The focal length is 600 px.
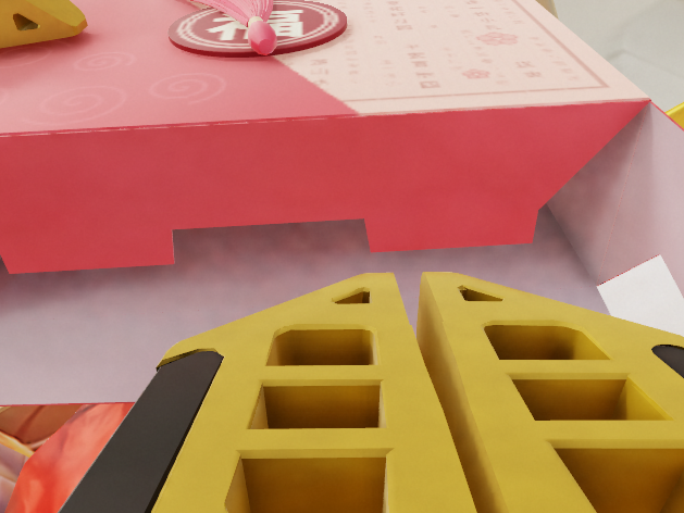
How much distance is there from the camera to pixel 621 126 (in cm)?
13.6

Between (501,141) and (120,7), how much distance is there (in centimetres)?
15.0

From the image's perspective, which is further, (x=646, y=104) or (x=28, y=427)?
(x=28, y=427)

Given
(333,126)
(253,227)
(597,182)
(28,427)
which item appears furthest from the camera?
(28,427)

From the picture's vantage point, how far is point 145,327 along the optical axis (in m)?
0.16

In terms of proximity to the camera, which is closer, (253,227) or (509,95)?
(509,95)

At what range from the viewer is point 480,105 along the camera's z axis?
0.13 meters

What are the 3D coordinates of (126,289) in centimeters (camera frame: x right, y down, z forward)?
(-6.1, 0.9, 17.2)

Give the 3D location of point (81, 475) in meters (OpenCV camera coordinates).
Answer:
(-0.348, 0.293, 0.806)

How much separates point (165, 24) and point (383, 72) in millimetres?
83

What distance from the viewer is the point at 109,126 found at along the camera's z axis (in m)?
0.13

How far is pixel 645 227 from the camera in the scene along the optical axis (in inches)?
5.44

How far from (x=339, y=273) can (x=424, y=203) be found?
0.128 ft

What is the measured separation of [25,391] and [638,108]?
0.16 metres

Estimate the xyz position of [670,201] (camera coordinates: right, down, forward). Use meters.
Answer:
(0.069, -0.012, 0.127)

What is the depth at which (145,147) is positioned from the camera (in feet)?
0.44

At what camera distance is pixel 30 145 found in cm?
13.2

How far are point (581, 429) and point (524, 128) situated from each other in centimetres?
10.2

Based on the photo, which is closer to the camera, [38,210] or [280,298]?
[38,210]

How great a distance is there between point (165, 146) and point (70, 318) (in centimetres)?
6.1

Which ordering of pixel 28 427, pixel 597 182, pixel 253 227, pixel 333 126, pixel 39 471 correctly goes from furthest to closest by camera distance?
pixel 28 427
pixel 39 471
pixel 253 227
pixel 597 182
pixel 333 126

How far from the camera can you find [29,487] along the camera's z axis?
831 millimetres

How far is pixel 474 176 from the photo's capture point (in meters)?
0.14
